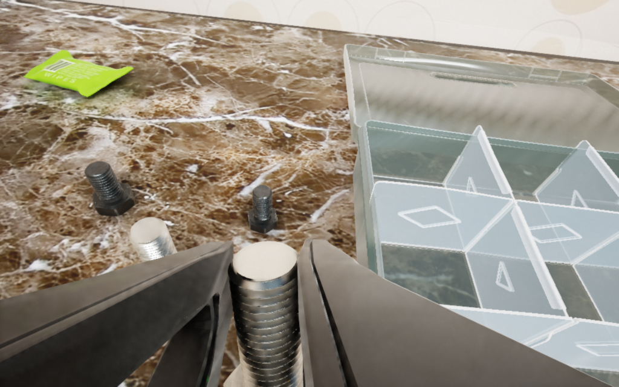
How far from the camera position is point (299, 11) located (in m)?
0.449

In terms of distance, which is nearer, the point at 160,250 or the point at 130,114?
the point at 160,250

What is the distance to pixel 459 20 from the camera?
45.6cm

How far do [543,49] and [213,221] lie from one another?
54.9cm

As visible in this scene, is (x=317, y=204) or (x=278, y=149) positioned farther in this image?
(x=278, y=149)

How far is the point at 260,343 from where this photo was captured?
0.067 meters

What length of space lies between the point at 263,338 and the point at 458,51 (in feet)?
1.520

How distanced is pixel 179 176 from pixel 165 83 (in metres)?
0.128

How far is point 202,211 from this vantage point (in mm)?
215

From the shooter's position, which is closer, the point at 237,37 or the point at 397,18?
the point at 237,37

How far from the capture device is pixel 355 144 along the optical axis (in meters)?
0.277

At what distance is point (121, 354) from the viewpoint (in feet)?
0.106

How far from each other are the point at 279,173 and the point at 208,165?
5.4 cm

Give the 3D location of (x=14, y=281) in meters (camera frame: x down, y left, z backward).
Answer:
(0.047, 0.158, -0.173)

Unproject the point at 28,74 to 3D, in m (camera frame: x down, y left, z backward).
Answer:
(-0.105, 0.247, -0.283)

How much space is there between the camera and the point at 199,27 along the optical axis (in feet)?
1.286

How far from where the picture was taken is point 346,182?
24.6 centimetres
